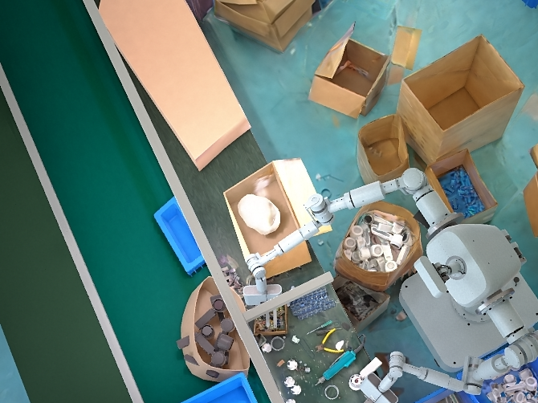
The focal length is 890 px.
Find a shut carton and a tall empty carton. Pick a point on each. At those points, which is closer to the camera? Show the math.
Shut carton: at (172, 34), depth ≈ 421.7 cm
Tall empty carton: at (441, 121), depth ≈ 498.0 cm
Depths: 421.7 < 498.0
Closer: shut carton
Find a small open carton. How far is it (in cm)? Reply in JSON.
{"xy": [351, 91], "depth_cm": 483.6}
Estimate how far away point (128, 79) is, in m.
3.078
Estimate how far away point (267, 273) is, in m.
3.884
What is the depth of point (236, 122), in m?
4.067
